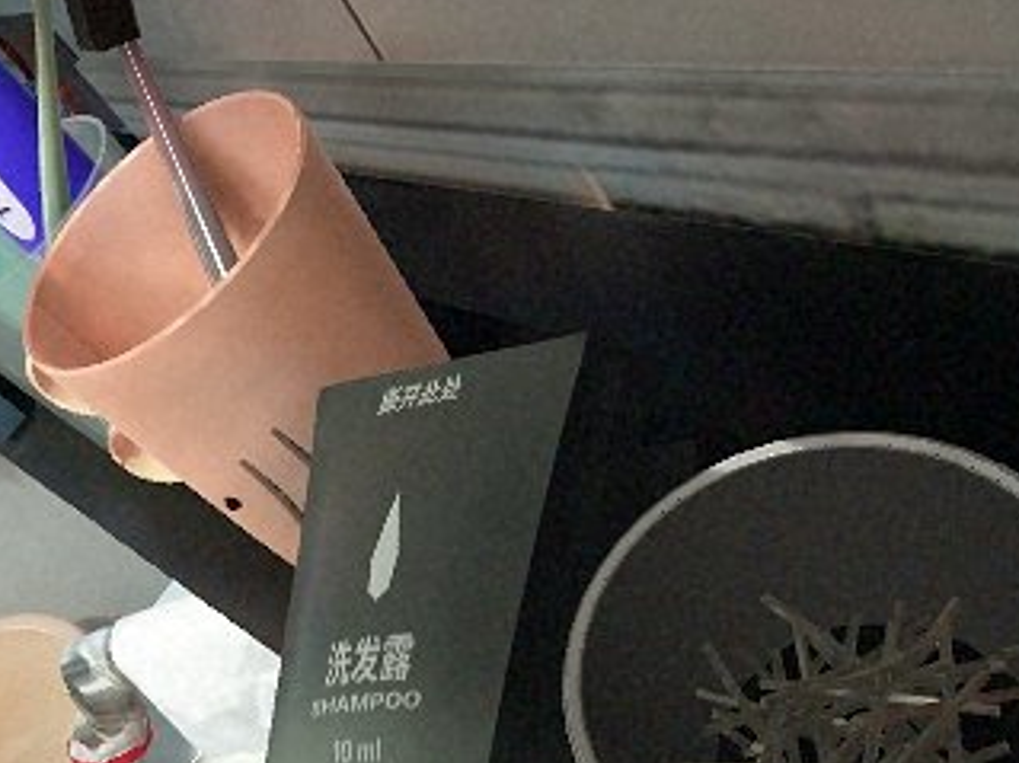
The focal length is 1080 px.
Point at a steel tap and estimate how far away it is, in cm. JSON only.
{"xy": [116, 703], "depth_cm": 48.8}
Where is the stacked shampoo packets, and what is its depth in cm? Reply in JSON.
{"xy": [356, 668], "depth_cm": 19.2}
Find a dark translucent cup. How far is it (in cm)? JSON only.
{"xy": [905, 630], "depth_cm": 17.3}
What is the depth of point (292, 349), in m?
0.230
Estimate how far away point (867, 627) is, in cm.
17.8
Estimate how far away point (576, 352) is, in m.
0.191
